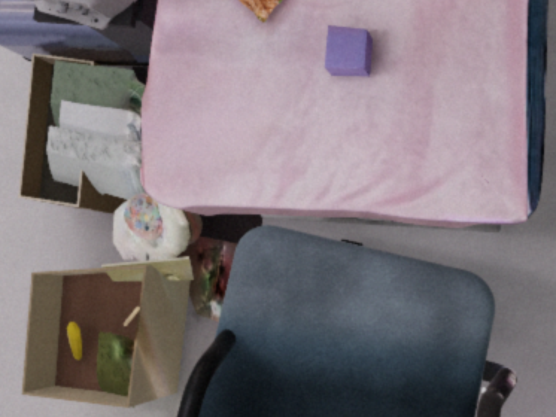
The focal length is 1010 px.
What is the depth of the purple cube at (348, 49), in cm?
179.3
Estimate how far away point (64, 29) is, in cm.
233.1
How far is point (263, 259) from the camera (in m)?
2.04
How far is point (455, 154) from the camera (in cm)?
171.8
